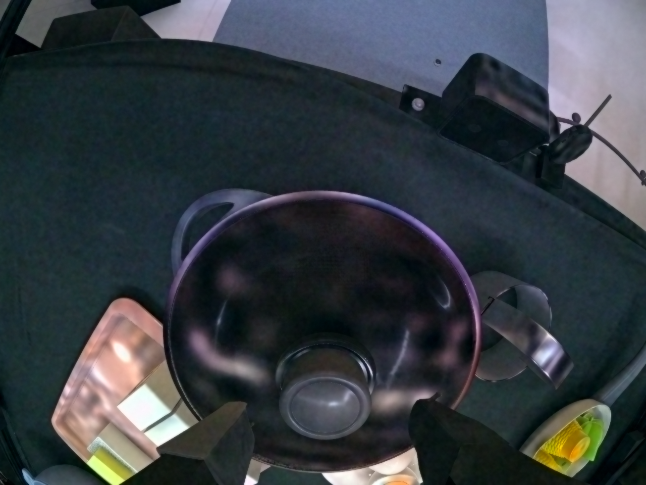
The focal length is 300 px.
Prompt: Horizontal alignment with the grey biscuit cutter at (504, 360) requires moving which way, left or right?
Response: right

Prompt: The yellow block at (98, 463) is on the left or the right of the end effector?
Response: left

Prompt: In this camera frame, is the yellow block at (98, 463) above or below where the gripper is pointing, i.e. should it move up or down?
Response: down

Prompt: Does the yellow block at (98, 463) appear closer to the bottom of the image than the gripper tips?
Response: yes

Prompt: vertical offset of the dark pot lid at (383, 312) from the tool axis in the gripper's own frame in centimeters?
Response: up 2.9 cm

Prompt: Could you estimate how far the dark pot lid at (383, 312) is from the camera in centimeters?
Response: about 8.9 cm

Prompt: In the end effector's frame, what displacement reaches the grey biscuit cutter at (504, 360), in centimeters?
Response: right 10.7 cm / down 2.8 cm / forward 6.5 cm

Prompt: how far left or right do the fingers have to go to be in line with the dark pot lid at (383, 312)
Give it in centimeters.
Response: right 1.6 cm

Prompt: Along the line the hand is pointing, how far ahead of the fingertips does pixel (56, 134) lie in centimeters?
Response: about 8.3 cm

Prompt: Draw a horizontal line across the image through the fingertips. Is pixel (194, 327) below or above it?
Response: above

